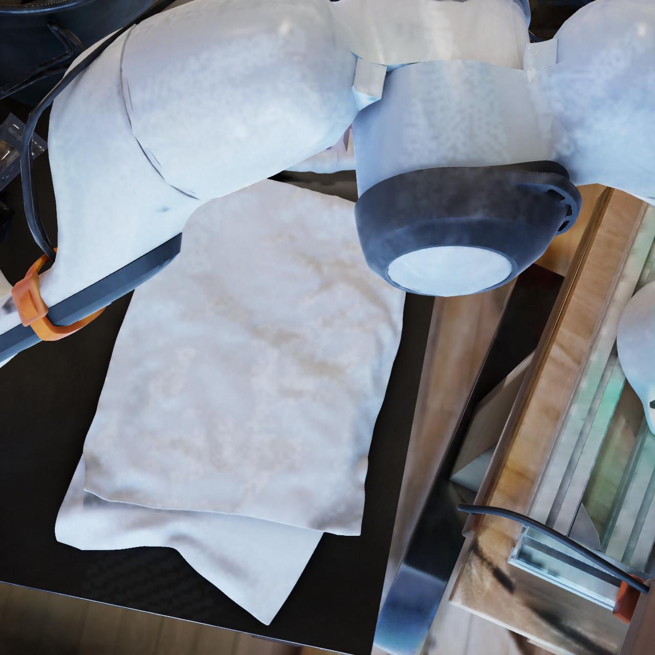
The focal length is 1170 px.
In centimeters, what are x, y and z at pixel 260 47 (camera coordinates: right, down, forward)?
(-3.4, -14.2, 59.4)

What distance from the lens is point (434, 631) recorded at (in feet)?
5.829

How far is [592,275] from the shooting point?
115.3 cm

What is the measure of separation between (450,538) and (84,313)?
1.092m

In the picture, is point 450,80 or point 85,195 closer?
point 450,80

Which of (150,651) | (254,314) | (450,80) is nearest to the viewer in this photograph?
(450,80)

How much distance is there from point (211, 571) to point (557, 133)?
0.548 metres

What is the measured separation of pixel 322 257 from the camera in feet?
3.656

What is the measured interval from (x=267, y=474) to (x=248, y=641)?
0.804 meters

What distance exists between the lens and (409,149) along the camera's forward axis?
2.019ft

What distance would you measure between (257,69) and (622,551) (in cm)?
63.2

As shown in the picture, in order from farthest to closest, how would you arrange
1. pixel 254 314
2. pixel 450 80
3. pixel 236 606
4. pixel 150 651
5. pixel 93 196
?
pixel 150 651
pixel 254 314
pixel 236 606
pixel 93 196
pixel 450 80

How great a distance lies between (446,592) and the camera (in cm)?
179.4

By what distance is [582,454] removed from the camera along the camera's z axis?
1.063m

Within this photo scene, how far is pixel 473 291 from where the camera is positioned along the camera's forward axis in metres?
0.649

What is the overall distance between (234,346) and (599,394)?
344 mm

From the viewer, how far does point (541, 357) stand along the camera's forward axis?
1.145 meters

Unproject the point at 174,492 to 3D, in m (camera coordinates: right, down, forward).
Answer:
(-0.134, 0.143, 1.020)

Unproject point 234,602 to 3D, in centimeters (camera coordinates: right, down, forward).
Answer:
(-8.1, 24.1, 102.6)

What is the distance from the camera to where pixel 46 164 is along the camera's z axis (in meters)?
1.118

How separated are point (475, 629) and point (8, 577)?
0.952 meters

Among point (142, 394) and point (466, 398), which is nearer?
point (142, 394)
